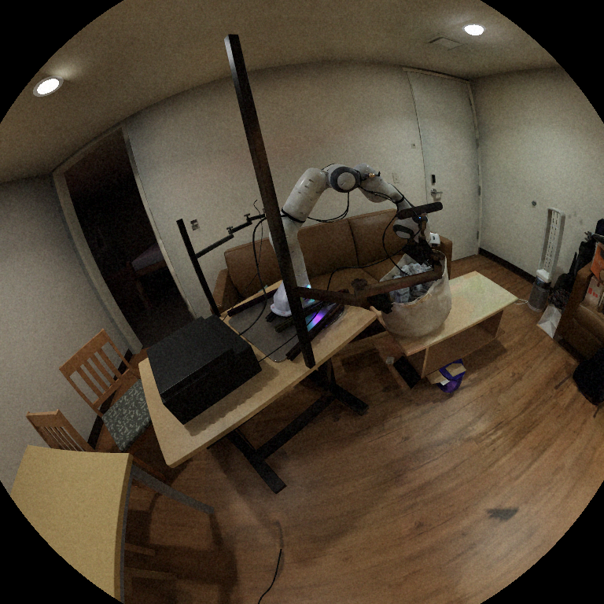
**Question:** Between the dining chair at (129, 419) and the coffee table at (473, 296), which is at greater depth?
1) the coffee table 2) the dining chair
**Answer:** 1

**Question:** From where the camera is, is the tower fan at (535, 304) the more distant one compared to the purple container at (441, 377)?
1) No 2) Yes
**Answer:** 2

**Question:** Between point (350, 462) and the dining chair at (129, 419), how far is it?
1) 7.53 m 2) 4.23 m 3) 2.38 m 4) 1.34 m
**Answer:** 4

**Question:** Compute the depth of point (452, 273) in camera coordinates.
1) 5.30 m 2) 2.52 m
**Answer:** 2

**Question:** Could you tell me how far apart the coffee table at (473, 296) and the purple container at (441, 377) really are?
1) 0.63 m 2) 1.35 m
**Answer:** 1

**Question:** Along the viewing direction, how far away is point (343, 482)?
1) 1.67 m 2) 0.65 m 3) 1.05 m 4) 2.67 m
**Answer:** 3

